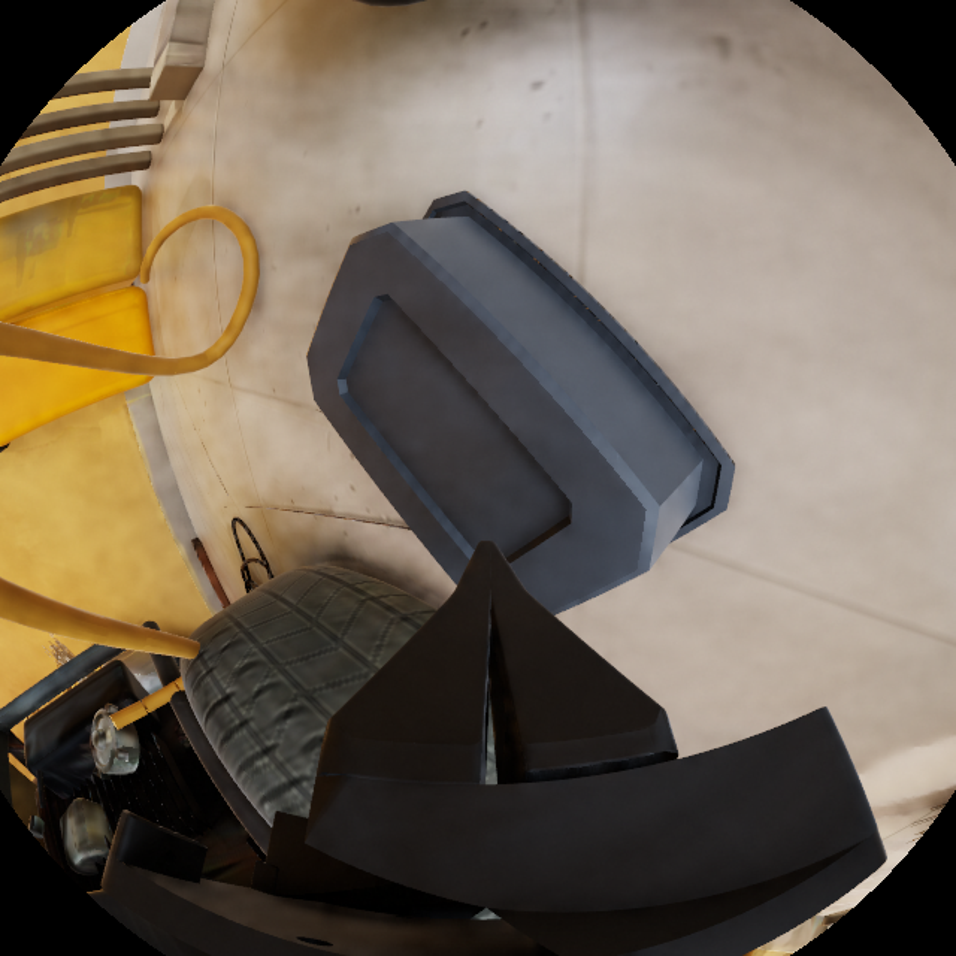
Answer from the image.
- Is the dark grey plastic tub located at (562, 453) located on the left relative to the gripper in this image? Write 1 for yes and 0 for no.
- 0
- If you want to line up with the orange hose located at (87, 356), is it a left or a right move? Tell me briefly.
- Hmm, left.
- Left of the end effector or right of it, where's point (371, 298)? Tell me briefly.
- Hmm, left.
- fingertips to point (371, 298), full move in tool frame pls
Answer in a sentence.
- In the end effector's own frame, reaching point (371, 298) takes a move of 4 cm to the left, 7 cm up and 6 cm forward.
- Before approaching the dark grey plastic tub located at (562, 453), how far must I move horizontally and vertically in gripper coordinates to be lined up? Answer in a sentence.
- The alignment correction needed for the dark grey plastic tub located at (562, 453) in the end effector's frame is 2 cm to the right and 3 cm up.
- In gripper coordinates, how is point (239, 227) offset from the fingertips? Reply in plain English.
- 20 cm to the left, 14 cm up and 24 cm forward in the hand's frame.
